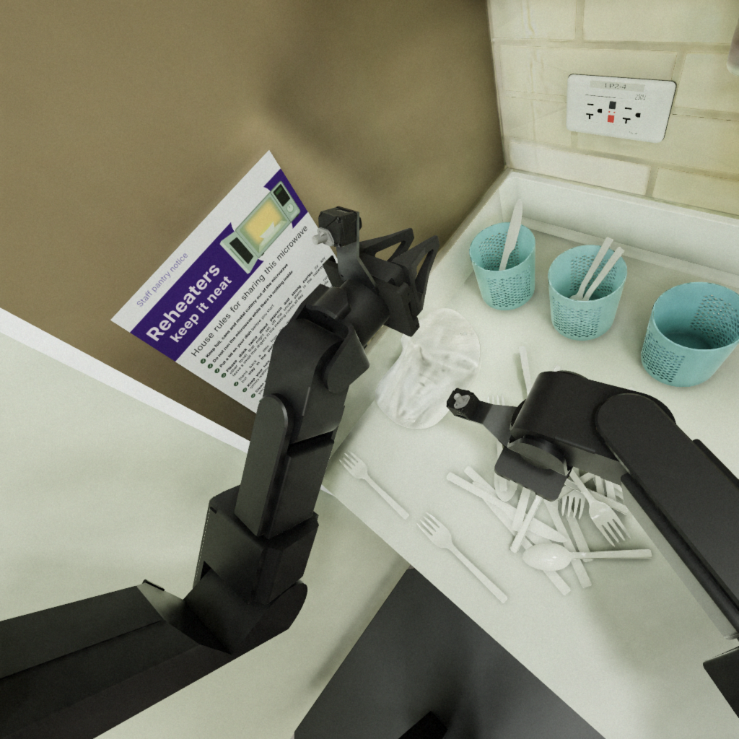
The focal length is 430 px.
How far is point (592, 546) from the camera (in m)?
0.513
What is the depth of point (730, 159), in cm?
48.6
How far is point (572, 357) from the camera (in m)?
0.624
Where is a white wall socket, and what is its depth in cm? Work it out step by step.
Pixel: (613, 95)
Edges: (566, 104), (670, 112)
Size in pixels = √((670 - 566)² + (112 - 104)²) = 104 px
Actual size ≈ 11.7 cm
Depth = focal length · actual size / size in pixels = 430 · 11.7 / 104 = 48.4 cm
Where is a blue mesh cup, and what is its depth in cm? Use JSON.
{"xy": [696, 353], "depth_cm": 47.6}
